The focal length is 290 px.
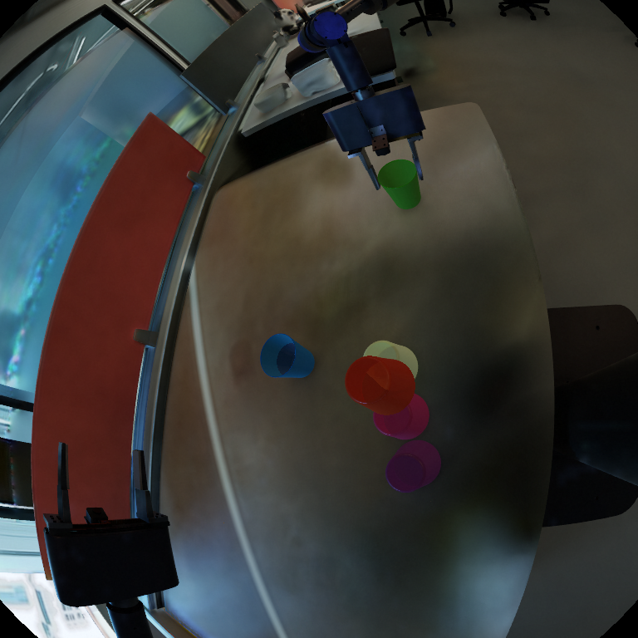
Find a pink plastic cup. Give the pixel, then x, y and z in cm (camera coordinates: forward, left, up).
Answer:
(416, 422), at (38.0, -13.8, -14.6)

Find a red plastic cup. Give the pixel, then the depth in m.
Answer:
(378,382), 0.316 m

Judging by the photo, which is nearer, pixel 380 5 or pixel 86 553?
pixel 86 553

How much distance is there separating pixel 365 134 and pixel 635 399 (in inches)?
20.46

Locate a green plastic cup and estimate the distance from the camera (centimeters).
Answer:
[409,193], 50.3 centimeters

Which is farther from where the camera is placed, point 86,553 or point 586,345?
point 586,345

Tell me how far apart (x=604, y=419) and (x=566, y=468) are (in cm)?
48.9

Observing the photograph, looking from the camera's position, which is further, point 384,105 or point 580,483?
point 580,483

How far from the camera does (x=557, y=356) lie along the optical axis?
0.575 metres

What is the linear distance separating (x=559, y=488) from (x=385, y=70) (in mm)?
1341

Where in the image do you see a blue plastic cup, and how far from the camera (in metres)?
(290, 355), 0.544 metres

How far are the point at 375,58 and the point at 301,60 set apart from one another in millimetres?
329

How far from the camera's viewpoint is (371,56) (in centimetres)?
78.5

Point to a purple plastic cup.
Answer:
(412, 460)

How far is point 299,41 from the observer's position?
0.354 meters

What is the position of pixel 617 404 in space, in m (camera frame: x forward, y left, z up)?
(0.172, -0.296, -0.084)

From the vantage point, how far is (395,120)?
0.392 meters

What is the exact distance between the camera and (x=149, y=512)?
0.815 ft

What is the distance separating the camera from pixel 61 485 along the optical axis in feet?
0.578

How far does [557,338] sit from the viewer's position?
586 mm

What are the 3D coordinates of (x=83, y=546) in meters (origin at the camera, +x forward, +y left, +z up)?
(0.157, 0.232, -0.224)

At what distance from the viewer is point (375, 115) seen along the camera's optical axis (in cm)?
39.4
